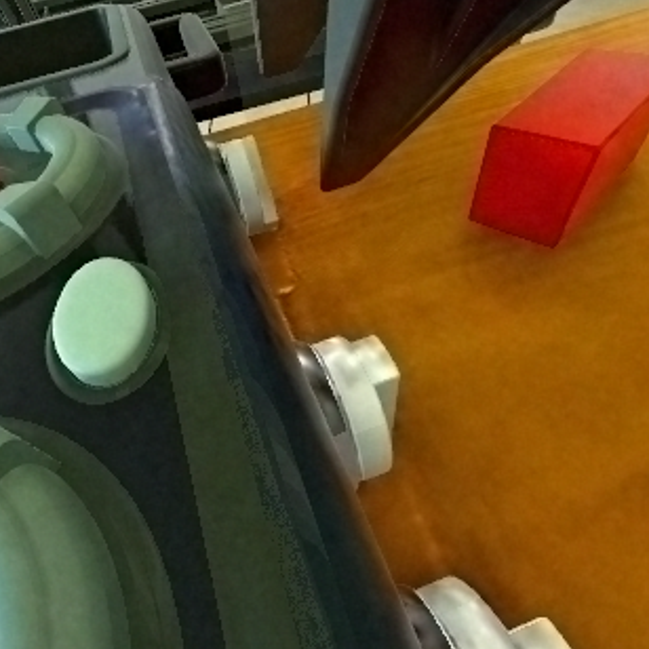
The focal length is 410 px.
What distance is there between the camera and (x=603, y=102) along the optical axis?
0.432 feet

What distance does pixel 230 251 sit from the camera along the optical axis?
0.08 m

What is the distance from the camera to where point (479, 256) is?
13.7cm

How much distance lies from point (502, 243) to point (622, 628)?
0.10 metres

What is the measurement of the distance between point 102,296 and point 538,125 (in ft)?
0.39

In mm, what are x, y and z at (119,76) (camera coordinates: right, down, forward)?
(-73, -81, 151)

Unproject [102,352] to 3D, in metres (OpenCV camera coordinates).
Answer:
(-0.034, 0.006, 0.058)

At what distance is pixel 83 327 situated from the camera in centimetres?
6.2

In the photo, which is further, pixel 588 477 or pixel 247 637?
pixel 588 477

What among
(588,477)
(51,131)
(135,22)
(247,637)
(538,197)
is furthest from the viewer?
(135,22)

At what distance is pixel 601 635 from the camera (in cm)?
6.5

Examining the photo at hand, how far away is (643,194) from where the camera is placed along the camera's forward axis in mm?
152

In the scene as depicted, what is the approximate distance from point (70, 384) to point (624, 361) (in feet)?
0.40

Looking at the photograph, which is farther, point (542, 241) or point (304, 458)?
point (542, 241)

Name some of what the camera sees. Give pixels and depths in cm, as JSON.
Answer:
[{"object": "red rectangular block", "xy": [563, 146], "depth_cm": 12.0}, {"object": "stove knob", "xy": [245, 175], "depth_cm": 12.9}]

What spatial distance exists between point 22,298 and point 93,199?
0.03m

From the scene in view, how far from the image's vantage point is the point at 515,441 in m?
0.09

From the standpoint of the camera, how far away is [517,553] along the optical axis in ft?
0.25
